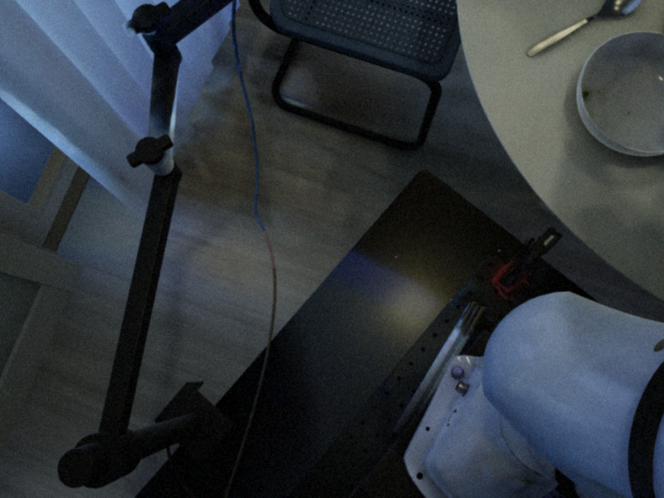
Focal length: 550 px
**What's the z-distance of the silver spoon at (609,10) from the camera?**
about 85.1 cm

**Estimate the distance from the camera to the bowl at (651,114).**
about 80.9 cm

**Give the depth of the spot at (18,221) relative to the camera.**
about 144.3 cm

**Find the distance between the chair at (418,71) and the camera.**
about 118.1 cm

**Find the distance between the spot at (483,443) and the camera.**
about 59.4 cm

